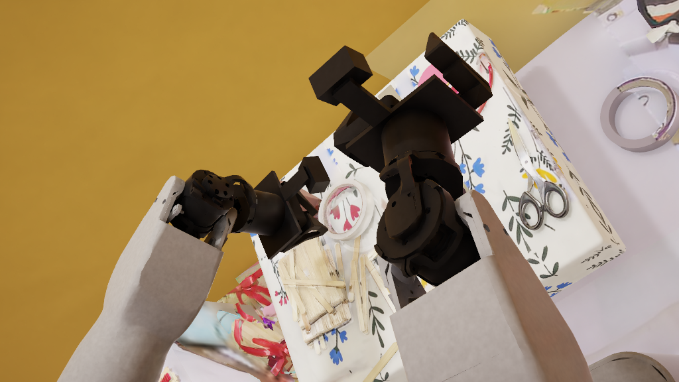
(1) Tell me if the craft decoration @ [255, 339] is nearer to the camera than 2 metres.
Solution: Yes.
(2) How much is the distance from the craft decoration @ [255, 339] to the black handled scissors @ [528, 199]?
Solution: Approximately 0.649 metres.
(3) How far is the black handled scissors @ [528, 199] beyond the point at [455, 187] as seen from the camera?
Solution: Approximately 0.343 metres.
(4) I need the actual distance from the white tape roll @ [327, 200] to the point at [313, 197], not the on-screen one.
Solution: Approximately 0.023 metres.
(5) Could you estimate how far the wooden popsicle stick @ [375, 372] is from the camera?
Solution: Approximately 1.010 metres.
